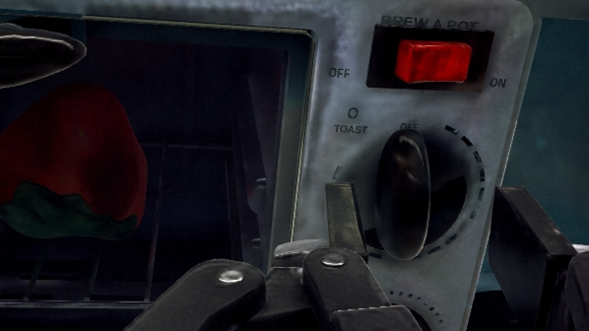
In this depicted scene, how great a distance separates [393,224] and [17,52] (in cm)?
9.9

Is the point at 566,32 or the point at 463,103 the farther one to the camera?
the point at 566,32

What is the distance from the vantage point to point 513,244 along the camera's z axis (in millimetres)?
153

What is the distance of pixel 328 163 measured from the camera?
18.3 centimetres

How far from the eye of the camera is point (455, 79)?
17.2cm

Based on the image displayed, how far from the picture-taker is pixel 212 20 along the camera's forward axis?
0.163 metres

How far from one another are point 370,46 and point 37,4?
8.0 centimetres

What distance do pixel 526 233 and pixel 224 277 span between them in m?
0.067

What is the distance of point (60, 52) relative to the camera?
0.487 ft

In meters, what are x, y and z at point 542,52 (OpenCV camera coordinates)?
(0.112, -0.051, 0.310)

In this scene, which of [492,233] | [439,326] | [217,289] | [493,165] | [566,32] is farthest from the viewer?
[566,32]

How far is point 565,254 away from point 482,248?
69mm

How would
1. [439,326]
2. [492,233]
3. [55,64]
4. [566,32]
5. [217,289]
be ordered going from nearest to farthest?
1. [217,289]
2. [55,64]
3. [492,233]
4. [439,326]
5. [566,32]

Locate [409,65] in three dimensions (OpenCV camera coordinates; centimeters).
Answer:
(2.8, -2.4, 16.7)

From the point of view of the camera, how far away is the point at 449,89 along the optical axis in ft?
0.578

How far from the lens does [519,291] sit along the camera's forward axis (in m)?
0.149

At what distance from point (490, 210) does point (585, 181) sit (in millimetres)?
160

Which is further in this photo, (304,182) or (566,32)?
(566,32)

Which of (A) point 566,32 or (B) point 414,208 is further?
(A) point 566,32

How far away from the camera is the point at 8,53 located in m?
0.143

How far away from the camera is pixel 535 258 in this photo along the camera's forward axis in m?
0.139

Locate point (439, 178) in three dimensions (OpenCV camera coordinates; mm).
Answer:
(40, 4, 190)

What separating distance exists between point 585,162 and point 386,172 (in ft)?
0.616
